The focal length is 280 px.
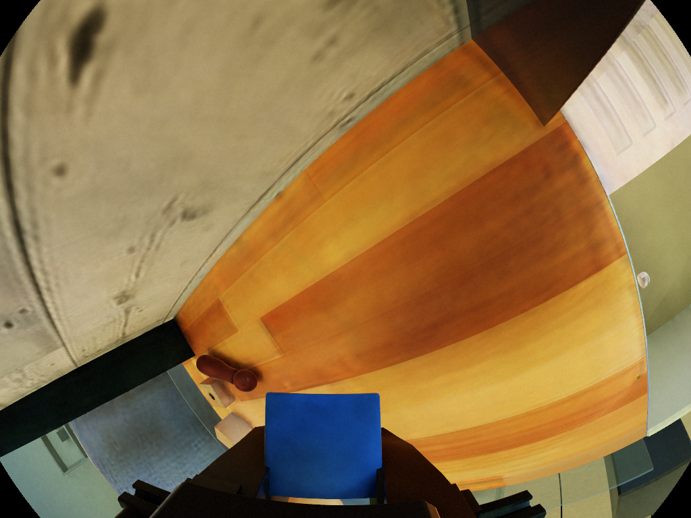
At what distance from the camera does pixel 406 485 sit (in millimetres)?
45

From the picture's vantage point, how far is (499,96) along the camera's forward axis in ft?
0.27

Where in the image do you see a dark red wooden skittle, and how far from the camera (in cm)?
(231,374), 19.5 cm

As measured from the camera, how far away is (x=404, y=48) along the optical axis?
0.07m

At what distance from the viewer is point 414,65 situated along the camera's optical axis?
84 mm

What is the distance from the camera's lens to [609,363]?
83 millimetres

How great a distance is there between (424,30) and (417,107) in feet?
0.12

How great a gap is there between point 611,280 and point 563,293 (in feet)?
0.08

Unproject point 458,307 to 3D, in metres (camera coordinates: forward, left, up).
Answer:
(0.114, -0.050, -0.021)

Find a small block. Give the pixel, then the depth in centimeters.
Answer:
(216, 396), 22.5 centimeters

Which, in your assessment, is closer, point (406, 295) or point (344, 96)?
point (344, 96)

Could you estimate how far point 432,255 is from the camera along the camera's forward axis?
0.373 feet

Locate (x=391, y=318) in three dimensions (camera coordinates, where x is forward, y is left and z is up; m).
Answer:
(0.131, -0.022, -0.029)

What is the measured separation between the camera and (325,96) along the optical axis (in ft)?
0.26

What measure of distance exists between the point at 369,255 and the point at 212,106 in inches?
3.62

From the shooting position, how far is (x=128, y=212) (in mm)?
66

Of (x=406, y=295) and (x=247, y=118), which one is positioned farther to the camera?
(x=406, y=295)

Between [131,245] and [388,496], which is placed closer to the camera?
[388,496]

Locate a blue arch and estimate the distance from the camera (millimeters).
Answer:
[333, 427], 59 millimeters

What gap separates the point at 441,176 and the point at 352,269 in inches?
2.37
